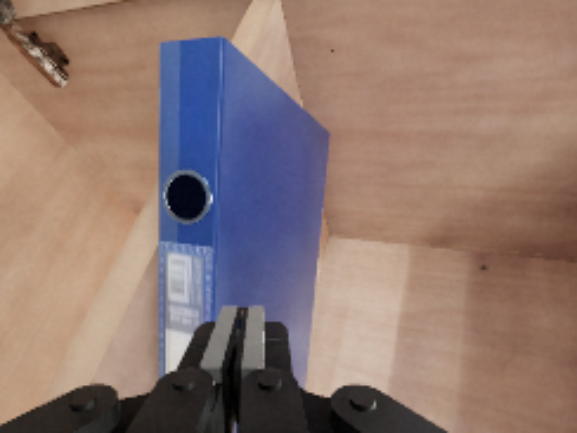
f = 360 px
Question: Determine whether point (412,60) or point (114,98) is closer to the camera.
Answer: point (412,60)

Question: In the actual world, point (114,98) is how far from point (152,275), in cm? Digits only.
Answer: 39.2

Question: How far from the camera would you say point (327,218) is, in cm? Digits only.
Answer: 60.1

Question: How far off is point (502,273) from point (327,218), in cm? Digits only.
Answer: 27.3

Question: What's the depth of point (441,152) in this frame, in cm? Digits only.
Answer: 43.9

